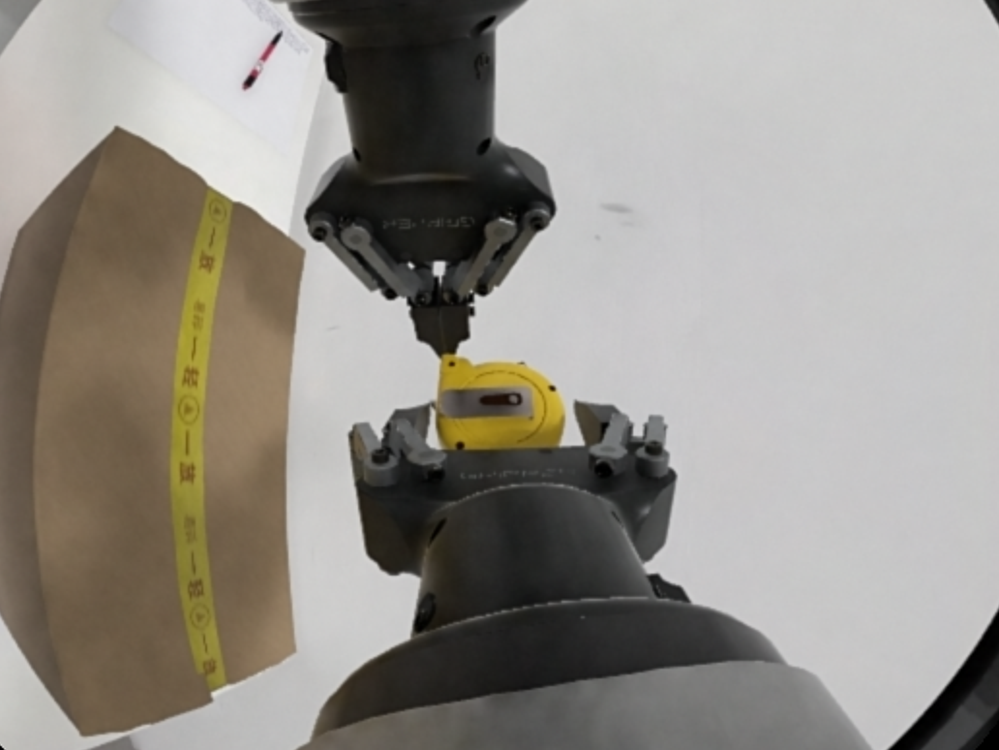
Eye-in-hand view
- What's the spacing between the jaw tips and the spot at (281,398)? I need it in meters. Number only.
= 0.129
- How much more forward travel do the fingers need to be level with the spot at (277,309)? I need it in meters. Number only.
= 0.015
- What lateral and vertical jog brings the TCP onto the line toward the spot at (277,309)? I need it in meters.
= left 0.131; up 0.051
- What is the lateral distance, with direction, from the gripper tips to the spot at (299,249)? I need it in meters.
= left 0.129
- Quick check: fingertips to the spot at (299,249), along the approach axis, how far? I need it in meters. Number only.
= 0.043
